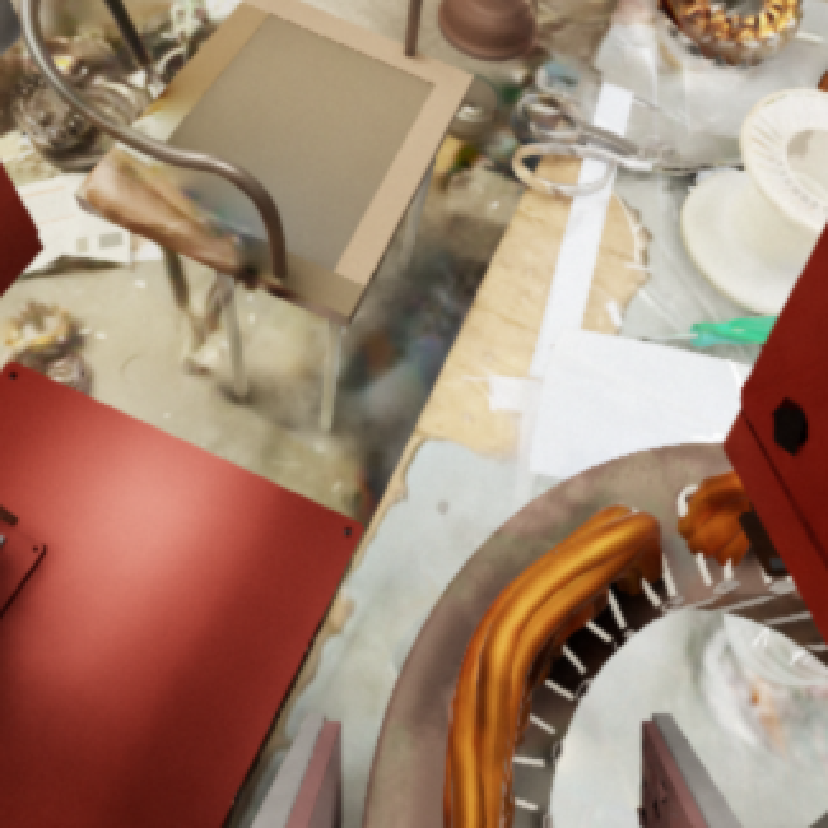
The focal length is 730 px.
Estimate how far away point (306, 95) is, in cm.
102.5
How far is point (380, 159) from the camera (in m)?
1.01
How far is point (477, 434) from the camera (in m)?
0.47
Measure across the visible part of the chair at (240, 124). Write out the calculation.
True span: about 47.5 cm
Edge pixels: (28, 50), (427, 190)
Apparent span = sqrt((427 - 28)^2 + (190 - 50)^2) = 423 px
